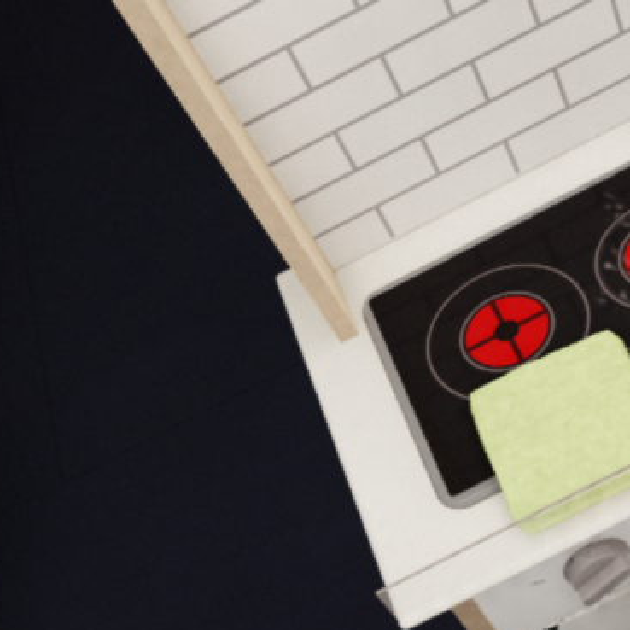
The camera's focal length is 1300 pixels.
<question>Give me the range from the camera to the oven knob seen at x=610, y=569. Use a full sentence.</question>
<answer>The picture puts the oven knob seen at x=610, y=569 at a depth of 791 mm.</answer>
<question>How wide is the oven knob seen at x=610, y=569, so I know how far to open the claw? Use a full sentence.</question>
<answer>Measured across, the oven knob seen at x=610, y=569 comes to 42 mm.</answer>
